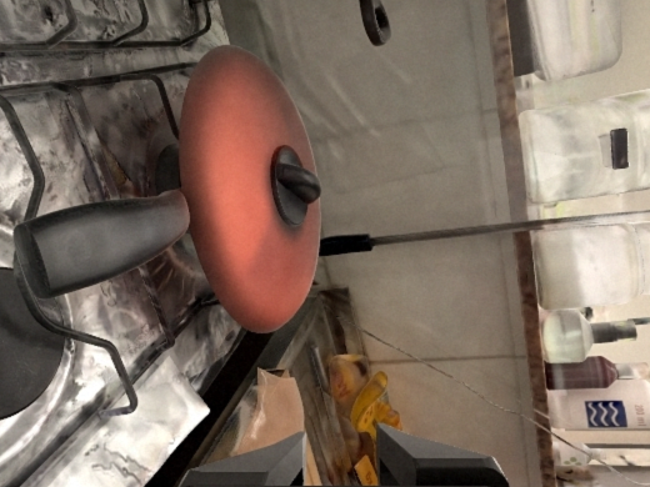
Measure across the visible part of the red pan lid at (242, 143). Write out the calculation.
Actual size ≈ 21.2 cm
Edge pixels: (223, 44), (278, 328)
Apparent size = √((278 − 223)² + (328 − 44)²) = 289 px
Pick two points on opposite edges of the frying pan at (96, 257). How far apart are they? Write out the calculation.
Actual size ≈ 2.8 cm
Edge pixels: (93, 202), (116, 277)
Apparent size = √((116 − 93)² + (277 − 202)²) = 78 px
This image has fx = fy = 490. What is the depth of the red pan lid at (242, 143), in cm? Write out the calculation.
Distance = focal length × actual size / apparent size = 490 × 21.2 / 289 = 35.9 cm
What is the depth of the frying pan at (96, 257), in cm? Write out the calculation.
Distance = focal length × actual size / apparent size = 490 × 2.8 / 78 = 17.6 cm
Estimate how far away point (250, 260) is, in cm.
33.9
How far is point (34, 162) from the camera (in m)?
0.239
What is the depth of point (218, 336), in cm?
43.7
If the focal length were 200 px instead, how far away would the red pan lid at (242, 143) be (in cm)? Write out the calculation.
Distance = focal length × actual size / apparent size = 200 × 21.2 / 289 = 14.7 cm
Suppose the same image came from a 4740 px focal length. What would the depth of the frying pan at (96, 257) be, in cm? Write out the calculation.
Distance = focal length × actual size / apparent size = 4740 × 2.8 / 78 = 170.2 cm
